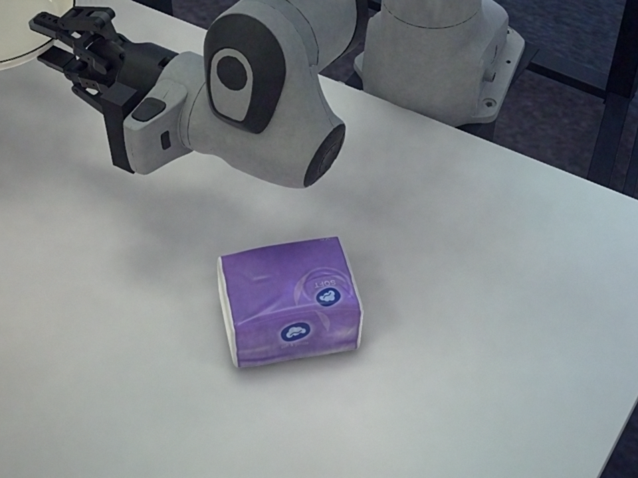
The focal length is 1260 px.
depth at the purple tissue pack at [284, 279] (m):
1.20
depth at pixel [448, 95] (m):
1.43
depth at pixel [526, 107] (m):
2.56
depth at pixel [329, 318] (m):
1.18
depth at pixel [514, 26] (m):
2.73
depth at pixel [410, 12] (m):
1.35
